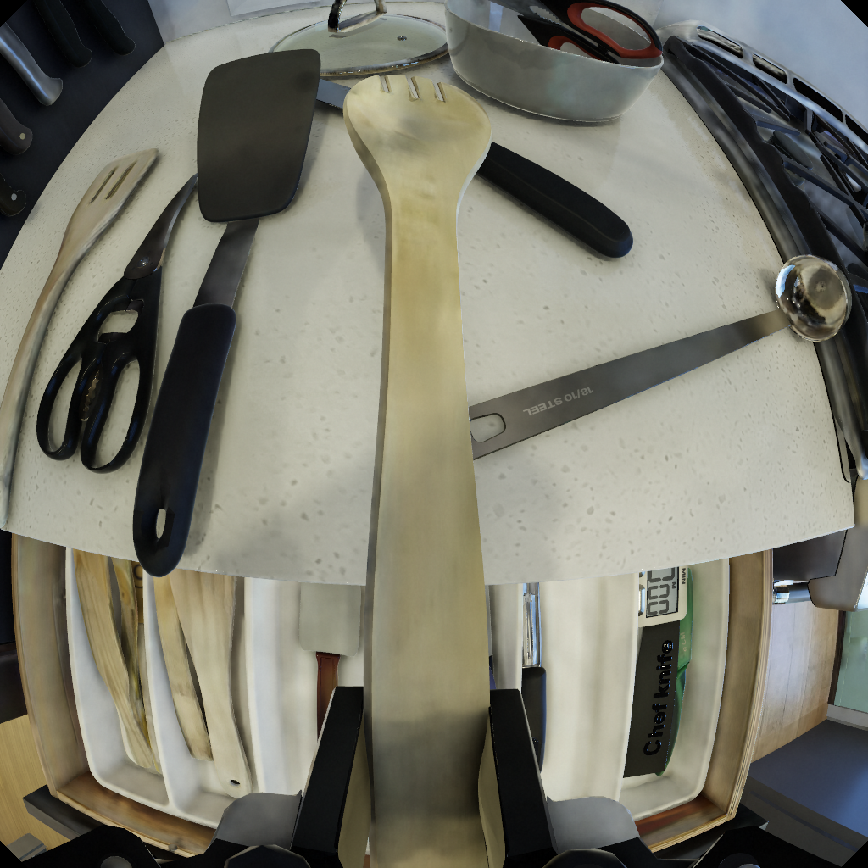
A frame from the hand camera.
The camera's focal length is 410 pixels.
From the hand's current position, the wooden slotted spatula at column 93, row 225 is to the left.
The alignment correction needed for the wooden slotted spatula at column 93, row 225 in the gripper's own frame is 0.232m left and 0.184m up.
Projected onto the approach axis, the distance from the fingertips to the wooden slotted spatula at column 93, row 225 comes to 0.142m.
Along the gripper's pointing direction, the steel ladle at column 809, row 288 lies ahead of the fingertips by 0.139m.
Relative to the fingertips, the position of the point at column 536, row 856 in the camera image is lower.
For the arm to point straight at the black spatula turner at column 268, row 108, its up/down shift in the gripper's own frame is 0.235m up.
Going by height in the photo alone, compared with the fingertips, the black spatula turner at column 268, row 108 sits higher.
